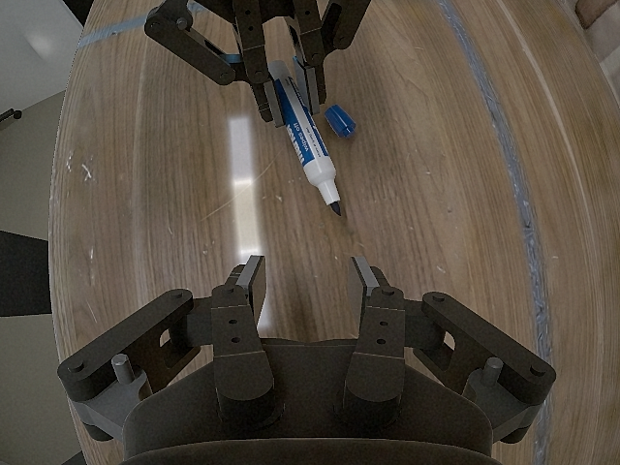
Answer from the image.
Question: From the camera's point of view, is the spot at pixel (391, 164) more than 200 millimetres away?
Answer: Yes.

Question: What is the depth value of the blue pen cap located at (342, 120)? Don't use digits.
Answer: Two hundred forty-seven millimetres.

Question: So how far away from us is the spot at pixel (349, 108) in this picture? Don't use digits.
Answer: Two hundred sixty-nine millimetres.

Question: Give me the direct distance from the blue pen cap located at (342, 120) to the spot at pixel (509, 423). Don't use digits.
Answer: Two hundred thirty-four millimetres.

